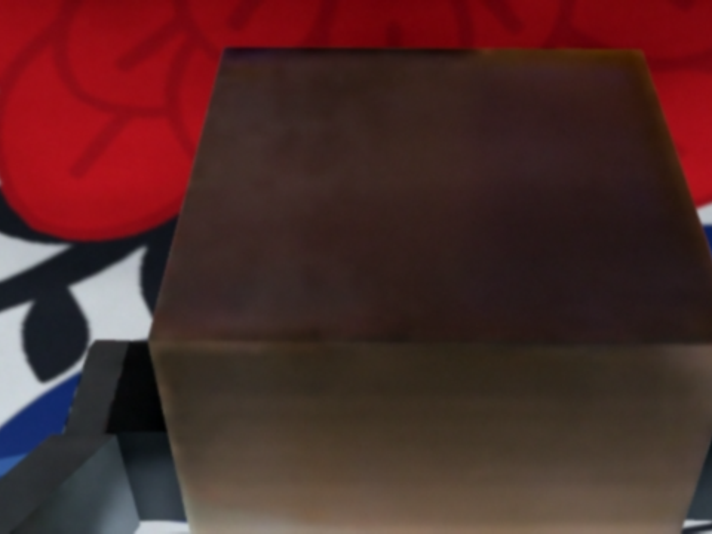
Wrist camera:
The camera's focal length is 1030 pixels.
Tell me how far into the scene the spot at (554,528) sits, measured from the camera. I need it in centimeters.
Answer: 12.2 centimeters.
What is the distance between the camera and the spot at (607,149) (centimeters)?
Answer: Its depth is about 12.5 centimeters.
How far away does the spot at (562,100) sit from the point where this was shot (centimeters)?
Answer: 13.3 centimeters.
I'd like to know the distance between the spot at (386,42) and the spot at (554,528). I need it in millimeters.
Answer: Somewhere around 102 millimeters.
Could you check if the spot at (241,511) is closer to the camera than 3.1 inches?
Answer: No.
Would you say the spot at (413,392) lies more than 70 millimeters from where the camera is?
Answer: Yes.
